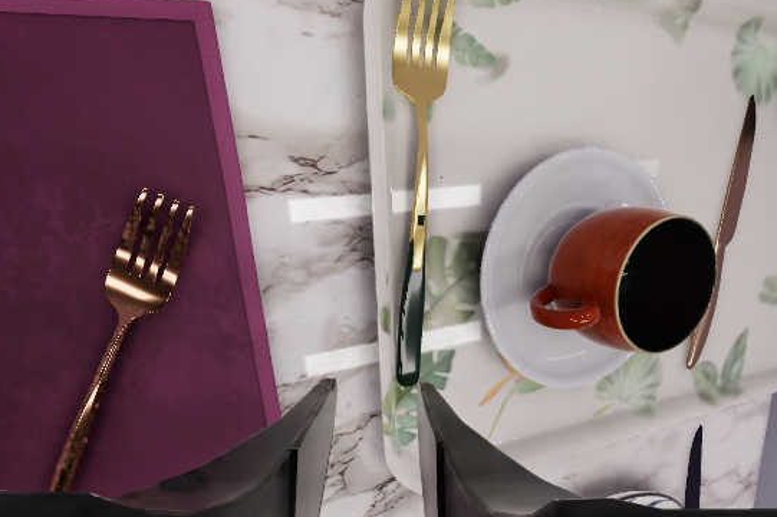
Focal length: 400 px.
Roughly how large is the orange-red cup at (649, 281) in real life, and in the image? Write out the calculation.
True size ~ 9.0 cm
Edges: (556, 251), (710, 302)
Apparent size = sqrt((710 - 556)**2 + (302 - 251)**2) = 162 px
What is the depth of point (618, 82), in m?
0.26
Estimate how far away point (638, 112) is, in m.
0.27
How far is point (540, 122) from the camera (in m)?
0.24
